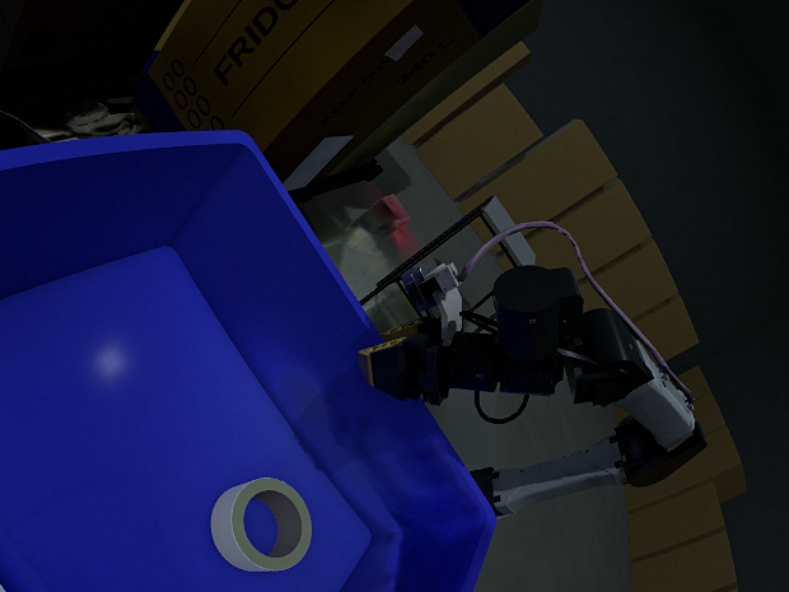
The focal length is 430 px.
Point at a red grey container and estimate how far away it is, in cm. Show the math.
Position in the image: (383, 210)
Endpoints: (347, 245), (400, 204)
Apparent size = sqrt((400 - 347)^2 + (245 - 204)^2) = 67 px
Physical size: about 38.5 cm
Distance from the camera = focal length * physical size / apparent size = 430 * 38.5 / 67 = 247.1 cm
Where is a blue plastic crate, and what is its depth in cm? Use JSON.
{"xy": [166, 355], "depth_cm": 47.2}
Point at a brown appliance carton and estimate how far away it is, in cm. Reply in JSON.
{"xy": [286, 54], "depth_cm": 105.4}
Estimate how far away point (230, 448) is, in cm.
47.5
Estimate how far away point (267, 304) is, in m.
0.503
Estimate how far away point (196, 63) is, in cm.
117.8
